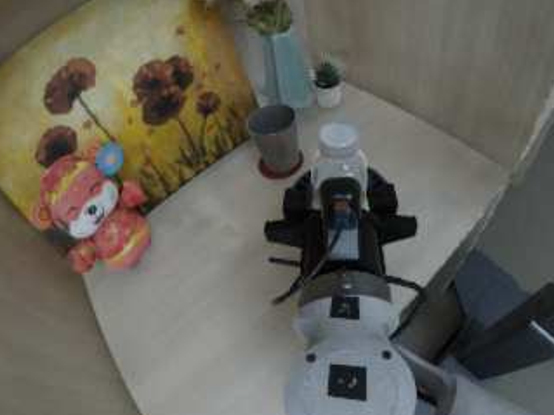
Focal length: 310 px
Prompt: How far away does the light blue vase near (x=278, y=73) sit from the point where this was shot?
Response: 569 mm

Prompt: the depth at the red plush toy near (x=96, y=219)?
Response: 432 mm

Prompt: What's the distance from my viewpoint to point (x=167, y=84)?
Response: 509 mm

Prompt: distance from camera to point (x=30, y=58)?
Response: 348 mm

Prompt: Estimate depth: point (x=447, y=363).
Response: 801 mm

Prompt: How much distance separates the camera from the grey mug near (x=275, y=120)?
Response: 563 mm

Prompt: Tell me the distance from the camera to the small potted succulent near (x=329, y=77).
Response: 607 mm

